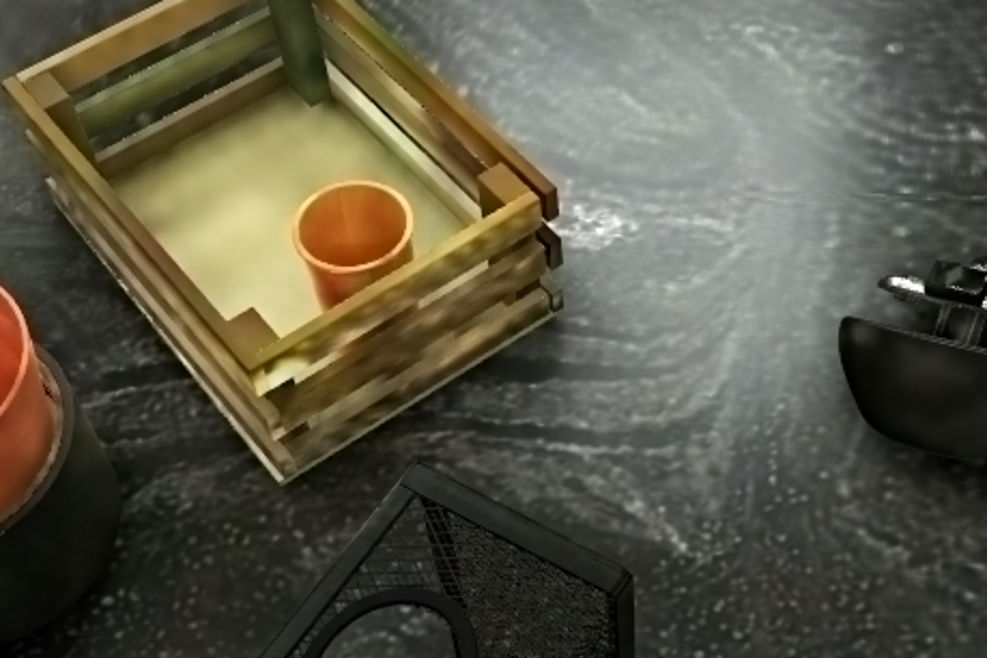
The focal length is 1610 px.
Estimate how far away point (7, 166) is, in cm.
59.1
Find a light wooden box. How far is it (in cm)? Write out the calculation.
Position in the image: (190, 233)
Opposite edges: (154, 5), (451, 379)
Apparent span = sqrt((451 - 154)**2 + (379 - 5)**2) = 478 px
Real span ~ 16.7 cm
Depth = focal length * real span / apparent span = 1610 * 16.7 / 478 = 56.2 cm
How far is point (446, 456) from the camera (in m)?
0.516
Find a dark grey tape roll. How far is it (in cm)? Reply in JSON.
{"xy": [20, 560], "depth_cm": 45.8}
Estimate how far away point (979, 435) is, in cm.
49.2
